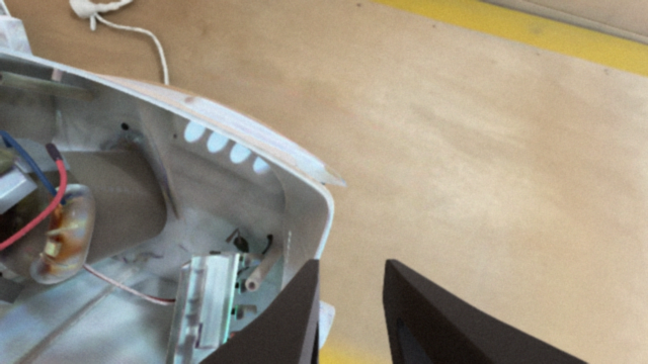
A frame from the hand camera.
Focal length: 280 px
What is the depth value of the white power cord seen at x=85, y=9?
29.8 cm
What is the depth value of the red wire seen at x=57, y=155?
11.5 cm
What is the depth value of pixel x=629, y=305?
23.3 cm
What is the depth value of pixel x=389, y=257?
24.2 cm
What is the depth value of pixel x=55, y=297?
18.6 cm
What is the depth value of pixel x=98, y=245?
15.8 cm
